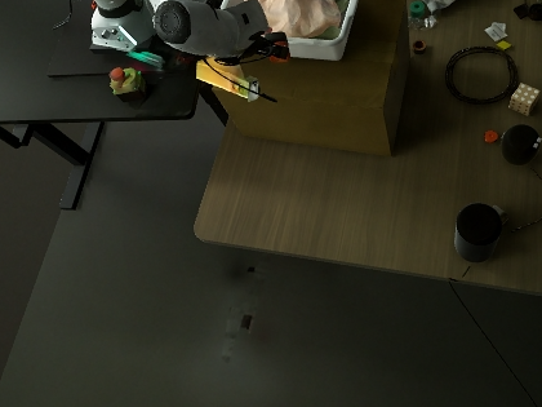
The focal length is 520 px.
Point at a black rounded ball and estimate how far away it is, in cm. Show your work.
Location: (525, 142)
Edges: (521, 124), (521, 165)
Size in pixels = 165 - 124 = 41 px
Actual size ≈ 10.7 cm
Depth = focal length * actual size / size in pixels = 520 * 10.7 / 41 = 135.7 cm
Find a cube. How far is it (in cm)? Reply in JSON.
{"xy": [527, 101], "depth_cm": 142.2}
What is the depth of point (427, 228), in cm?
137.5
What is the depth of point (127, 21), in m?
1.472
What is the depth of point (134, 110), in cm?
150.1
